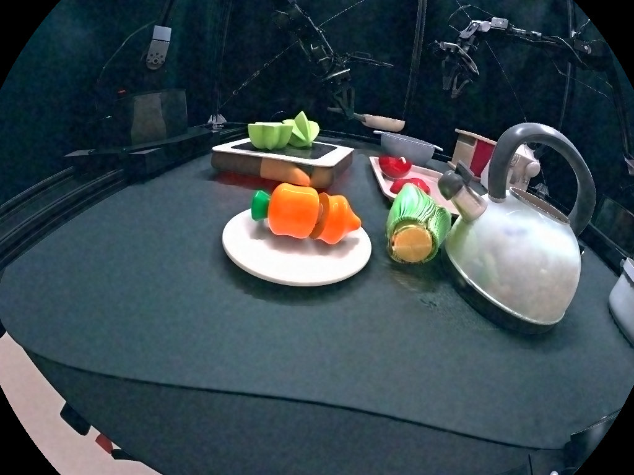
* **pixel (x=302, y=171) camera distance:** 234 millimeters
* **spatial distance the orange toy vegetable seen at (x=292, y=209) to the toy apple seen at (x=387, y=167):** 229 millimeters
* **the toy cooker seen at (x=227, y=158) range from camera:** 252 millimeters
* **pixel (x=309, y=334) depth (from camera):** 104 millimeters
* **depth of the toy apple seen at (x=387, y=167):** 325 millimeters
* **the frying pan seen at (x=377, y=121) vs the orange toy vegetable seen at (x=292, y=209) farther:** The frying pan
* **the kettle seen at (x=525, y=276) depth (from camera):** 99 millimeters
